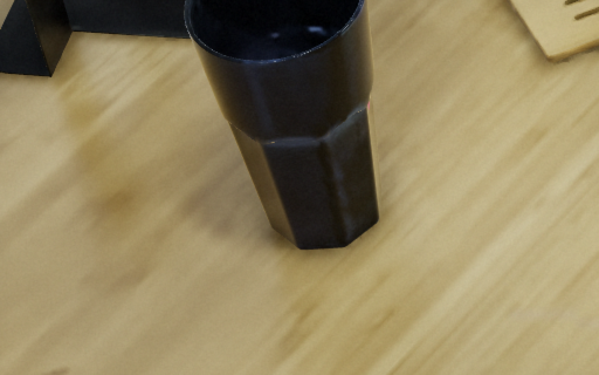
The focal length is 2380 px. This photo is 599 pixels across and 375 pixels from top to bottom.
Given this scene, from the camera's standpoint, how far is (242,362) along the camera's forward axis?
3.380ft

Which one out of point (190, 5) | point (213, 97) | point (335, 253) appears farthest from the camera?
point (213, 97)

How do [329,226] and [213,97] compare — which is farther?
[213,97]

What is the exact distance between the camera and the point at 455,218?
106.6 cm

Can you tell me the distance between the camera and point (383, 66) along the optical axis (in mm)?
1140

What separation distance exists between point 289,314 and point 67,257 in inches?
4.52

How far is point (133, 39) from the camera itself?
1184mm

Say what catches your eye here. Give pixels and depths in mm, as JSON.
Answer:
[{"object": "black cup", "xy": [294, 96], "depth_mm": 980}]

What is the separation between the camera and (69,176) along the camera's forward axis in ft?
3.696

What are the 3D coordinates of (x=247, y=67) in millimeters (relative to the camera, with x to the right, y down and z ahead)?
(-21, -49, 968)

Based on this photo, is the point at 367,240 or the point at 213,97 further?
the point at 213,97

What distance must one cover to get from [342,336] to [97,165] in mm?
168

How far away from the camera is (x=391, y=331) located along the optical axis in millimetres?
1028

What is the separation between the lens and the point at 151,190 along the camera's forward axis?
111.1cm

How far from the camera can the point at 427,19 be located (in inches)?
45.55

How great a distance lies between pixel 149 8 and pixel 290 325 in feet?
0.743

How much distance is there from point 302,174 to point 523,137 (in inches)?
4.85

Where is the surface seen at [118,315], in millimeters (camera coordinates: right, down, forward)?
(-81, 57, 1061)
